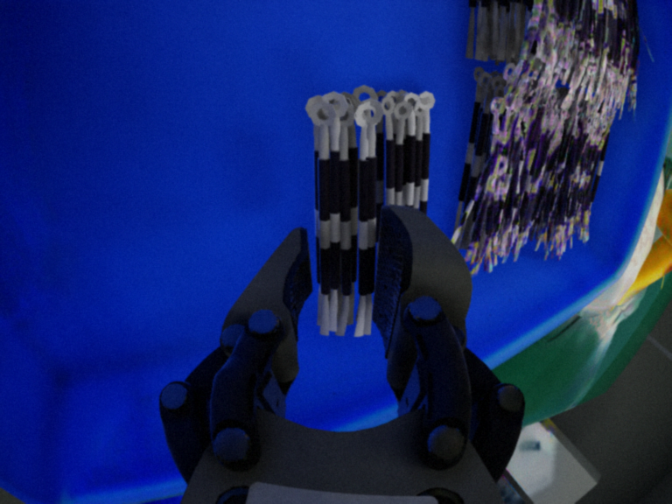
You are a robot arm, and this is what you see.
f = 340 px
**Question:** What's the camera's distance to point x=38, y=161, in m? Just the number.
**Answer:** 0.094

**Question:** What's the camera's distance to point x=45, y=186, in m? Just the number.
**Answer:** 0.099

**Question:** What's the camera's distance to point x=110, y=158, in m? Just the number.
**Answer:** 0.108

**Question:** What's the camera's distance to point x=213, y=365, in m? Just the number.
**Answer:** 0.090

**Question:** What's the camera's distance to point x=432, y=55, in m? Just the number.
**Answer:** 0.140

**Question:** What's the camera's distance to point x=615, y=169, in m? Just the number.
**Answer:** 0.204

